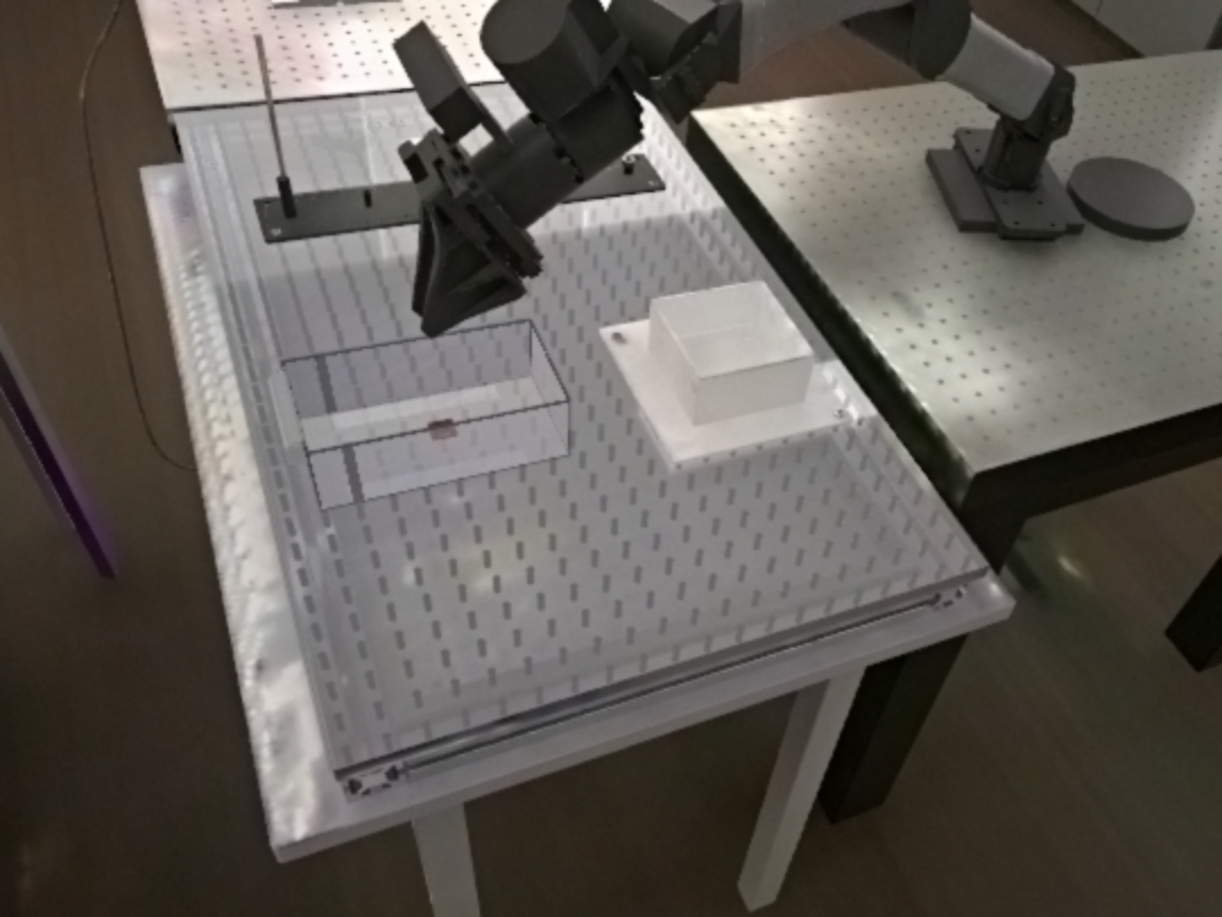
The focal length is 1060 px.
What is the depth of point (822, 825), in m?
1.506
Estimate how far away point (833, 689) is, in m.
1.003
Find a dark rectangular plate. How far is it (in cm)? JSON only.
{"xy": [383, 213], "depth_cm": 102.6}
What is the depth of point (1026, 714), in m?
1.675
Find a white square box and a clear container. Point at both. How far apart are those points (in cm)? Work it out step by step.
White square box: at (698, 363), depth: about 94.4 cm
Clear container: at (505, 404), depth: about 88.3 cm
Offset across the image: about 16.2 cm
Depth offset = 94.4 - 88.3 = 6.1 cm
Distance = sqrt(offset across the image^2 + depth offset^2) = sqrt(16.2^2 + 6.1^2) = 17.3 cm
